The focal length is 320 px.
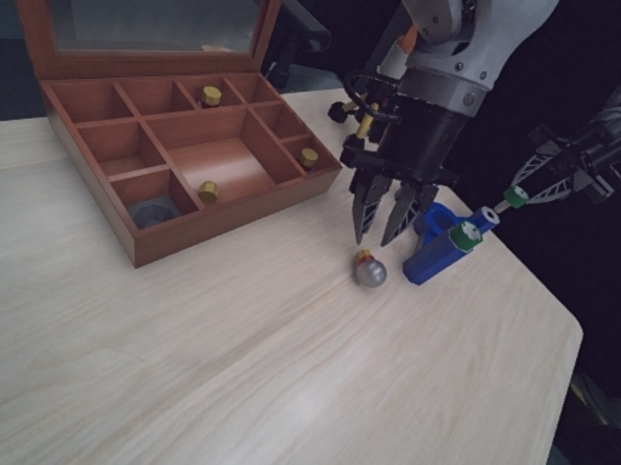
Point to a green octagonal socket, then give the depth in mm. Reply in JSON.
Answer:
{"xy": [514, 194], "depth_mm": 467}

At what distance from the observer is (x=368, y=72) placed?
1.208 feet

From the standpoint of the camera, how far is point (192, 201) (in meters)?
0.29

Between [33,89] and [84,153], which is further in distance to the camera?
[33,89]

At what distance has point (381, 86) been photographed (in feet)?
1.53

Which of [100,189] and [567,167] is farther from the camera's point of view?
[567,167]

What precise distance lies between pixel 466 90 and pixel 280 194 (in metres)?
0.20

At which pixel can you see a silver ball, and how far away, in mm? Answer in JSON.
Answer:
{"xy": [374, 276], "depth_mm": 355}

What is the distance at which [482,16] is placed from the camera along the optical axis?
23.8 cm

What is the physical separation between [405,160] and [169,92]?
29.0cm

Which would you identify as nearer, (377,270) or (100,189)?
(100,189)

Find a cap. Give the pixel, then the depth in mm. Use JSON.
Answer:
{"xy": [211, 191], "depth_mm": 339}

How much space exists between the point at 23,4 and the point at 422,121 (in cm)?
33.6

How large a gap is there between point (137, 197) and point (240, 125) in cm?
17.3

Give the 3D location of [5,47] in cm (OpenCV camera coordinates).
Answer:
(-53.1, -32.2, 55.3)

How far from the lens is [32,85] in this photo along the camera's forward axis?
0.53 m

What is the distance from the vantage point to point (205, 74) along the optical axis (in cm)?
40.1

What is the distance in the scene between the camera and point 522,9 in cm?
23.3

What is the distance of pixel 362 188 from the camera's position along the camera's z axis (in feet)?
1.10

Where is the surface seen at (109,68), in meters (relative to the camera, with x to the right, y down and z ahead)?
(-0.205, -0.168, 0.325)
